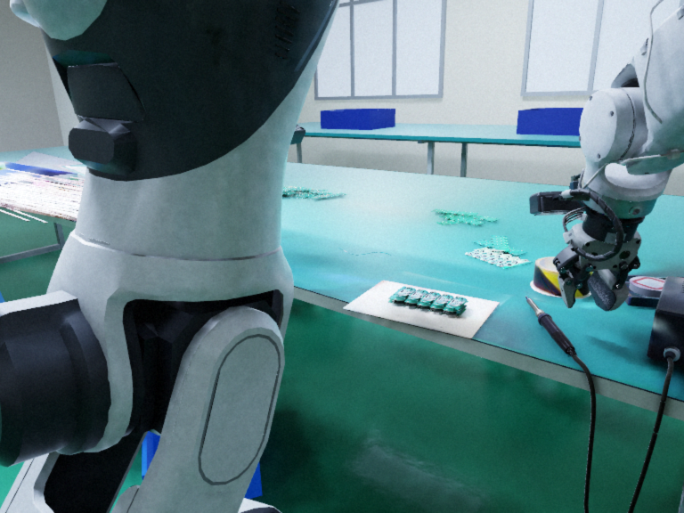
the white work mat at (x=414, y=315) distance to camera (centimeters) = 75.7
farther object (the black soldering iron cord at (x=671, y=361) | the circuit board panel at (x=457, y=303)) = circuit board panel
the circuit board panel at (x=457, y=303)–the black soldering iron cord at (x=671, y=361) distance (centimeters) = 27.0
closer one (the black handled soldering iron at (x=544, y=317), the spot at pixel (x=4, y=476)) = black handled soldering iron at (x=544, y=317)
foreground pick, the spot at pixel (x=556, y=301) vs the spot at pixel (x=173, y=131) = spot at pixel (x=173, y=131)
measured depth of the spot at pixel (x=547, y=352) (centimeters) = 65.2
